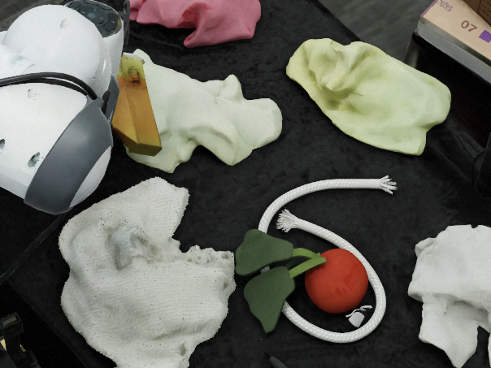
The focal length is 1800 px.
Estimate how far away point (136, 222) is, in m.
2.22
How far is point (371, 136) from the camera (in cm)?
237.5
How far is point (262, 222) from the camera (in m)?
2.29
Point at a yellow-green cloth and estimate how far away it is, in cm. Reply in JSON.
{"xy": [397, 111], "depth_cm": 236.6}
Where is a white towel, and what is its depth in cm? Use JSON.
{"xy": [120, 261], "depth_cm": 219.6}
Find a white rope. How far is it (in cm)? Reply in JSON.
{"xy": [286, 218], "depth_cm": 229.6}
